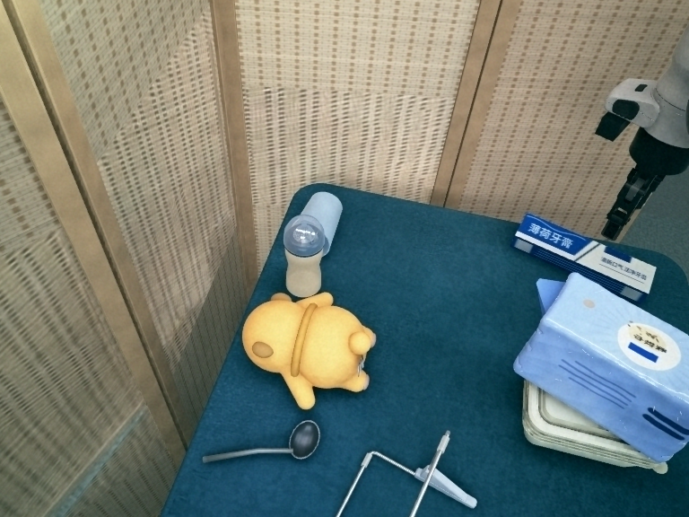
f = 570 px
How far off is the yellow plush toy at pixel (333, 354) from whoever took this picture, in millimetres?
726
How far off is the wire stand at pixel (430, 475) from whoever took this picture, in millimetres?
570
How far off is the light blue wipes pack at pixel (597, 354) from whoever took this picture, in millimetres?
620
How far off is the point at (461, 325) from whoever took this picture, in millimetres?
873
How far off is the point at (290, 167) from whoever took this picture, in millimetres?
1163
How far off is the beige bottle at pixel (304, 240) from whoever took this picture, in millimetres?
784
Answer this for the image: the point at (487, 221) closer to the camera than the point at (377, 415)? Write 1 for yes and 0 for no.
0
